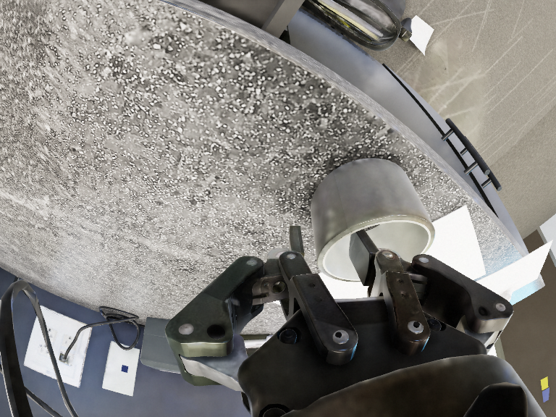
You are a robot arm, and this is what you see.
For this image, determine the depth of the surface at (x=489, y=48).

It's roughly 738 mm from the lens.

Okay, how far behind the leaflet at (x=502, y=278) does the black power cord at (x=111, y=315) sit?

The gap is 109 mm.

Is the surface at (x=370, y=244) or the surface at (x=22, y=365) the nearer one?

The surface at (x=370, y=244) is closer.

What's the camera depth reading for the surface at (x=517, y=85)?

It's about 829 mm away.

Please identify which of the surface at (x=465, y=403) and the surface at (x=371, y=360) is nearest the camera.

The nearer one is the surface at (x=465, y=403).

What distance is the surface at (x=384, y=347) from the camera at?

73 mm from the camera.

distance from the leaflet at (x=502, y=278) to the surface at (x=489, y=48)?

That's roughly 1024 mm.

